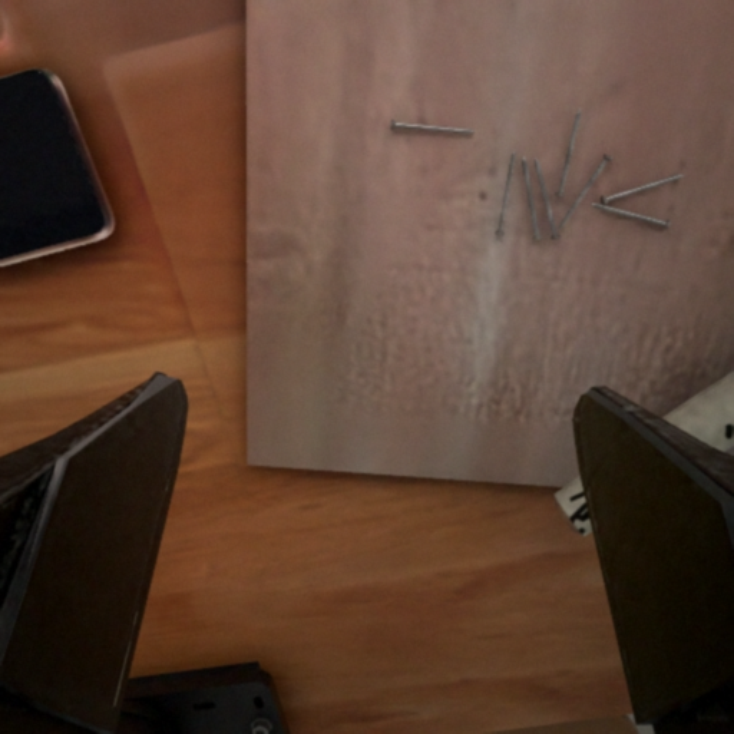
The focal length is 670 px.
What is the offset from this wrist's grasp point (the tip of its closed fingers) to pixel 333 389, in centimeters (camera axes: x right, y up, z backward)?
(-2.0, -0.9, -21.0)

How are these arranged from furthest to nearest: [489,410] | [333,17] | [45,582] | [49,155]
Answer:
[489,410] > [49,155] > [333,17] > [45,582]

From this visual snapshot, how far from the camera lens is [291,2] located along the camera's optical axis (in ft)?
0.938

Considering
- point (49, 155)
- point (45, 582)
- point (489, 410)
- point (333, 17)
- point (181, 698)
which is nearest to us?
point (45, 582)

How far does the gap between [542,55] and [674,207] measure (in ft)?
0.308

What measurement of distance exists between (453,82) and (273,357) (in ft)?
0.515

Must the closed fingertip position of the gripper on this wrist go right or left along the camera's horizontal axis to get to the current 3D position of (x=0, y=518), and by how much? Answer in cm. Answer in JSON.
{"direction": "left", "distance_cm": 4.7}

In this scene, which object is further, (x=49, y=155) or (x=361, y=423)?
(x=361, y=423)

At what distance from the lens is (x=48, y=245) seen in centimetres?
32.5

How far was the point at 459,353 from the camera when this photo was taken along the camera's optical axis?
34.3 cm

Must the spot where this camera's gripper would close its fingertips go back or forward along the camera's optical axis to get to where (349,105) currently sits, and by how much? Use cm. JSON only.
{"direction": "forward", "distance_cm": 15.9}

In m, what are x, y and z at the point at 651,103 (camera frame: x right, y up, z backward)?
(0.127, 0.117, -0.298)

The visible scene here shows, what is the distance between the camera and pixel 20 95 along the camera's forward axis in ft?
0.984

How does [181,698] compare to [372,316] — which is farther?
[181,698]

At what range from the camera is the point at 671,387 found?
34.8cm

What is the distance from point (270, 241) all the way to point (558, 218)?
5.43 inches

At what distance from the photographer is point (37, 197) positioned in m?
0.316

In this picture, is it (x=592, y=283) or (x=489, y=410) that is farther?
(x=489, y=410)

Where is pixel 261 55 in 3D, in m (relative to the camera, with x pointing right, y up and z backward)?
(-0.046, 0.137, -0.294)

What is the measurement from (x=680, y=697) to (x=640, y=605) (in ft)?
0.055

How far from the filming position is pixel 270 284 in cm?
33.1

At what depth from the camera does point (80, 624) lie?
99mm

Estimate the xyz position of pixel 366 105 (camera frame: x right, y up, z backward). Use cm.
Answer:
(0.0, 11.7, -30.0)

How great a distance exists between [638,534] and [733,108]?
0.261m

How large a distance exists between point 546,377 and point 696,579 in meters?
0.257

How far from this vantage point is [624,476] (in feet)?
0.396

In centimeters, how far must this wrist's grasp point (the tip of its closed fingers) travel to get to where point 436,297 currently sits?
19.7
